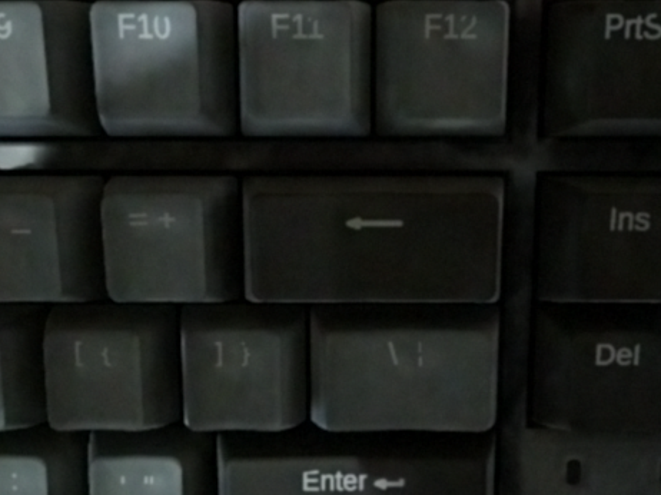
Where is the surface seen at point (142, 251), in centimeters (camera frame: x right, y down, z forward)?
(-2.5, 0.0, 10.8)

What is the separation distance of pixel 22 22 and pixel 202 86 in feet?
0.077

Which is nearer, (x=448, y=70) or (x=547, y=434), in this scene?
(x=448, y=70)

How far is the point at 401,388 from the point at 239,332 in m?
0.023

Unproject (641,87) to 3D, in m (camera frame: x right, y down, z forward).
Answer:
(0.039, -0.020, 0.101)

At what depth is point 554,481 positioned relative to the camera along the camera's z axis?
125 mm

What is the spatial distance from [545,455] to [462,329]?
0.094 feet

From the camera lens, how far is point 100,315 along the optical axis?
0.117 metres

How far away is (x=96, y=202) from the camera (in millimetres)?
116

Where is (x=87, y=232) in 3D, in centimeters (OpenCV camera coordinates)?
(-3.3, -0.2, 11.4)

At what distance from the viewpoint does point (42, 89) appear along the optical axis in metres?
0.103

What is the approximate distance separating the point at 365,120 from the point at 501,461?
0.056 m

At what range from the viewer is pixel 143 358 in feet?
0.370

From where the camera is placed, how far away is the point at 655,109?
101mm

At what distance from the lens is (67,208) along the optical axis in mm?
109

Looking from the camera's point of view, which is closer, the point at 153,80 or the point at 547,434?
the point at 153,80

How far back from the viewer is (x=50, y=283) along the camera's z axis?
0.109 m

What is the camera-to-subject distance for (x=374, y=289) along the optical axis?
0.108 meters

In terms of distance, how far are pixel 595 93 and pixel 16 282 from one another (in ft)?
0.260
